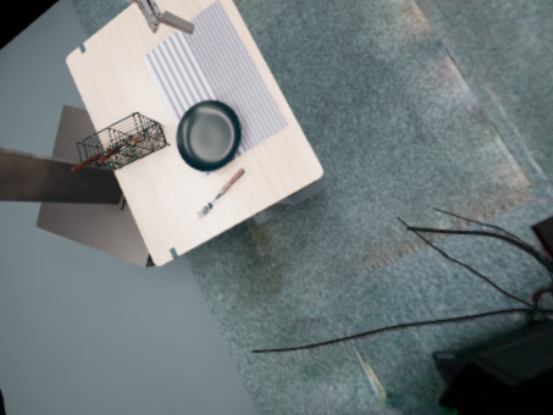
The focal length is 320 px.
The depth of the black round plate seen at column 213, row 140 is 96 centimetres.
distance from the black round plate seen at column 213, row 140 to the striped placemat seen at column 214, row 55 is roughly 26 centimetres
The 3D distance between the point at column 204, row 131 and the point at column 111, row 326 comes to 147 centimetres.
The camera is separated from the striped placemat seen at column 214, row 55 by 97 centimetres.
